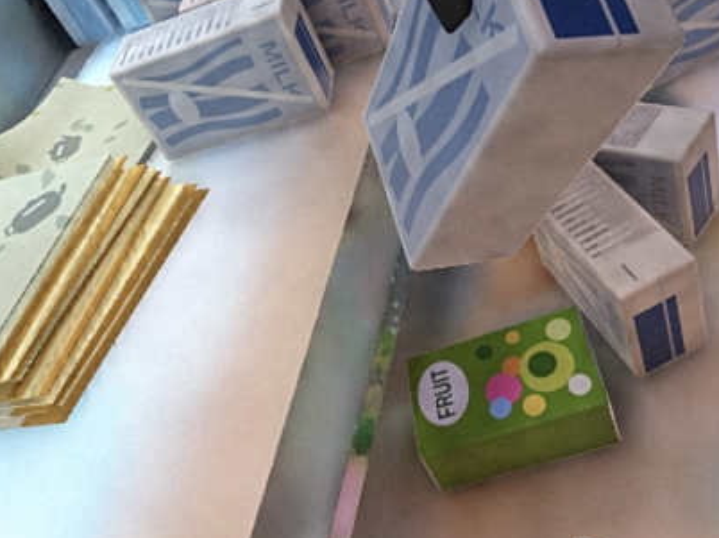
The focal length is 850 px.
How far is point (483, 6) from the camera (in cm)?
20.5
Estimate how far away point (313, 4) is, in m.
0.467
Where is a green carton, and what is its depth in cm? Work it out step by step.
Pixel: (485, 413)
Opposite edges: (415, 431), (599, 373)
Span in pixels = √((599 - 415)² + (431 - 373)²) = 193 px
Actual span ≈ 9.1 cm
Depth = focal length · actual span / span in pixels = 850 · 9.1 / 193 = 40.1 cm
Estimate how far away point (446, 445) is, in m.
0.406
